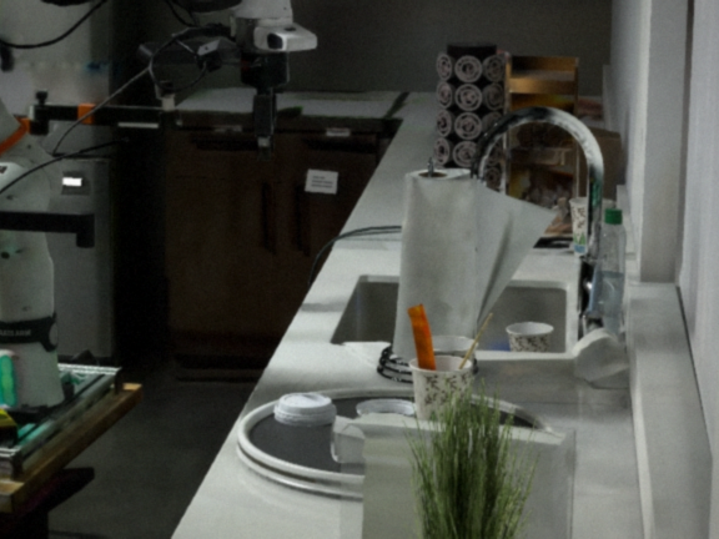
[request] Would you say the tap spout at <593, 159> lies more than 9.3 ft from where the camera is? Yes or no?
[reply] Yes
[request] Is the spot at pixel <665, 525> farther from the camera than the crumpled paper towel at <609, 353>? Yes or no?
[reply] No
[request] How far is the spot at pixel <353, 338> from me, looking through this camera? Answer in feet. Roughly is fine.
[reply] 13 ft
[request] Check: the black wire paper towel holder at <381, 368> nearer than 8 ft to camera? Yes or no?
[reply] No
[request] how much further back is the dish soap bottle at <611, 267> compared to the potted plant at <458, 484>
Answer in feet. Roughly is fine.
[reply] 5 ft
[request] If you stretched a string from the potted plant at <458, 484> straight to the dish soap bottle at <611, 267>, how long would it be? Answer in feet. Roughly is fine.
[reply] 5 ft
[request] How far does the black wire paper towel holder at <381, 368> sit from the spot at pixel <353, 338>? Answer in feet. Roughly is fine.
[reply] 2 ft
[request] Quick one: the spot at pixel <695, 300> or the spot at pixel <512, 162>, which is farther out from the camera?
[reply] The spot at pixel <512, 162>
